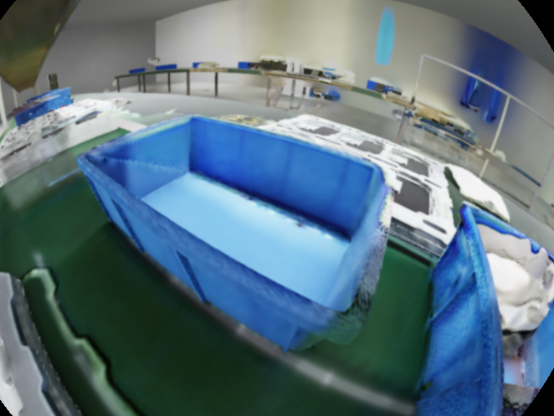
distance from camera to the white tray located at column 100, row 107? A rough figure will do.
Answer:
32 cm
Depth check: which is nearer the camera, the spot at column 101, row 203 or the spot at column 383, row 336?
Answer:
the spot at column 383, row 336
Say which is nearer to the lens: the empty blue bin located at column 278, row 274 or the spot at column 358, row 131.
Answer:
the empty blue bin located at column 278, row 274
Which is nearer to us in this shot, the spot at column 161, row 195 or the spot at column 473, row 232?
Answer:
the spot at column 473, row 232
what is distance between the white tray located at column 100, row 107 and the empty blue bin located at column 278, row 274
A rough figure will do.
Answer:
46 cm
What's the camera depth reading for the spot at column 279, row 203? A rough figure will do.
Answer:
20 cm
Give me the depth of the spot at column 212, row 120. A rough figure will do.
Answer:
20 cm
